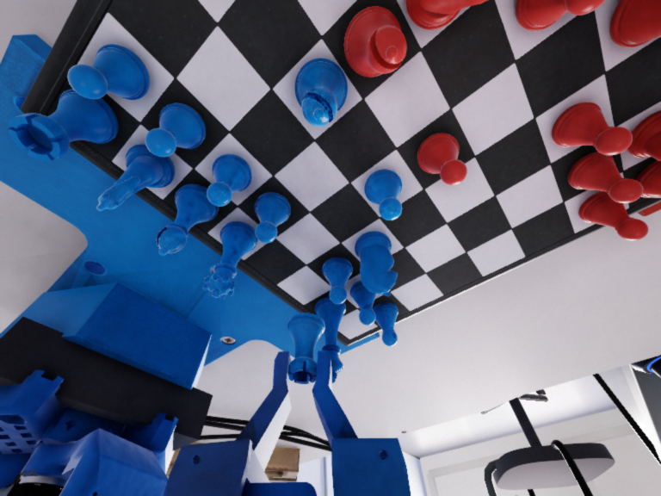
which nearer the red bishop located at (367, 32) or the blue rook located at (306, 333) ... The red bishop
nearer of the surface at (643, 201) and the blue bishop located at (316, 85) ... The blue bishop located at (316, 85)
farther object (the surface at (305, 59) | the surface at (404, 261)) ... The surface at (404, 261)
depth order the surface at (378, 344) vs the surface at (225, 134) - farther ... The surface at (378, 344)
est. distance the blue bishop located at (316, 85) to the surface at (643, 201) ... 14.6 cm
